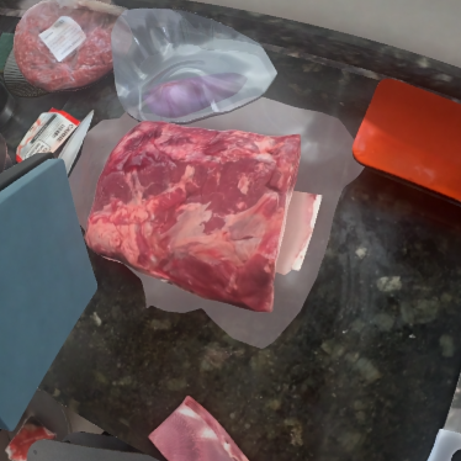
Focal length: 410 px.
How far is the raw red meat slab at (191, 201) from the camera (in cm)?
49.6
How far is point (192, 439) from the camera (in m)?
0.398
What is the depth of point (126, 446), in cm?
85.5
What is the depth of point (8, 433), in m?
1.039
